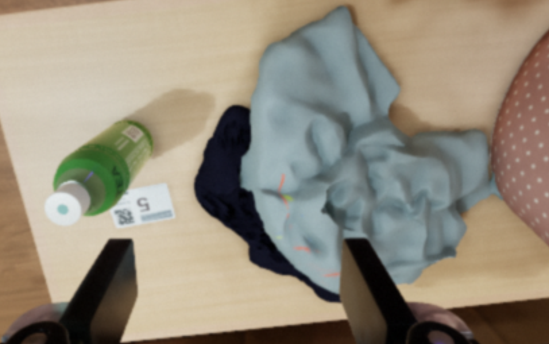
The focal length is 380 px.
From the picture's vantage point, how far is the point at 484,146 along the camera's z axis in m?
0.513

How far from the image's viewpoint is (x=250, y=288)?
584mm

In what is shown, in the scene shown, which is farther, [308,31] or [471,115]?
[471,115]

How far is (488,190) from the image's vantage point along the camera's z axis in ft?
1.810

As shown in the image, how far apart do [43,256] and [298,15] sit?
0.487 m

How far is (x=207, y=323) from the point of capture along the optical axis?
598mm

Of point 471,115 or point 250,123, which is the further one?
point 471,115

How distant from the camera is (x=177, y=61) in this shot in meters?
0.463

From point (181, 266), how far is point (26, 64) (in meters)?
0.344

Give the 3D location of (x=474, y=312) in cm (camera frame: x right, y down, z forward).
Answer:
(49.3, 34.6, 104.6)

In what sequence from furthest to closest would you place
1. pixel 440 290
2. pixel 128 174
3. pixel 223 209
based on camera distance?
pixel 440 290, pixel 223 209, pixel 128 174

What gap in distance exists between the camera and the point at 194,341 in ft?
3.332

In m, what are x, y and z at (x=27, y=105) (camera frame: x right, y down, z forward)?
(-0.321, -0.086, 0.461)

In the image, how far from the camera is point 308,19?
1.519 ft

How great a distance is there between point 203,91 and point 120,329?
0.405 meters

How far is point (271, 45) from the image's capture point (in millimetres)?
454

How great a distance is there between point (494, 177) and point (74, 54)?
1.864ft

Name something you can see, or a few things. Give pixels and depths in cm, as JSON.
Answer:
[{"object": "light blue shirt", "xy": [325, 132], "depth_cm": 44.0}, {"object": "green bottle", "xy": [101, 167], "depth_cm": 33.3}, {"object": "card", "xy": [135, 204], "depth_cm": 51.9}]
